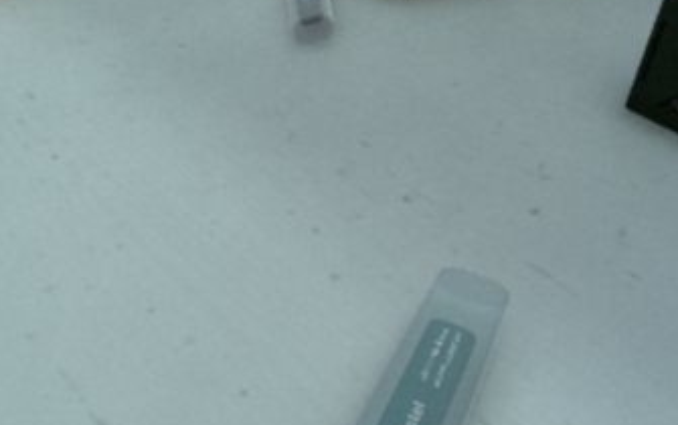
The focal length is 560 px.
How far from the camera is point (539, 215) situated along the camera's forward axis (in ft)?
0.682

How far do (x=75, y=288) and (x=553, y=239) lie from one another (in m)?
0.165

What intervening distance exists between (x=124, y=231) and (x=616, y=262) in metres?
0.175

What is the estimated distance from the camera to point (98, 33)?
0.342m

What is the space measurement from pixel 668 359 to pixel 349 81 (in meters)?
0.192

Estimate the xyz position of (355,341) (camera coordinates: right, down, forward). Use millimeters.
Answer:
(5, 39, 168)

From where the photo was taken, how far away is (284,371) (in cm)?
16.1

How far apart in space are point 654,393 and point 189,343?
0.135 m

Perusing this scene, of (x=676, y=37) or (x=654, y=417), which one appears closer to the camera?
(x=654, y=417)

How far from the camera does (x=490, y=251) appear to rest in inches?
7.65

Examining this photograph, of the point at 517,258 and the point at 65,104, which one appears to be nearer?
the point at 517,258

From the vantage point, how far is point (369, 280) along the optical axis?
0.612ft

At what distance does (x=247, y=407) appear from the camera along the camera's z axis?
152mm

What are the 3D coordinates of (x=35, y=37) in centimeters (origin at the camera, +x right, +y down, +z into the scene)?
(-17.6, -10.1, 34.0)

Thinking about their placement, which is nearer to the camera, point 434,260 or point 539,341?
point 539,341

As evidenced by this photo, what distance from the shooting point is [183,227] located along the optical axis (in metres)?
0.210

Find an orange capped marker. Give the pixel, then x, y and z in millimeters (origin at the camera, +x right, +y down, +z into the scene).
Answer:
(314, 5), at (-13, -114, 319)

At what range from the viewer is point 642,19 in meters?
0.336
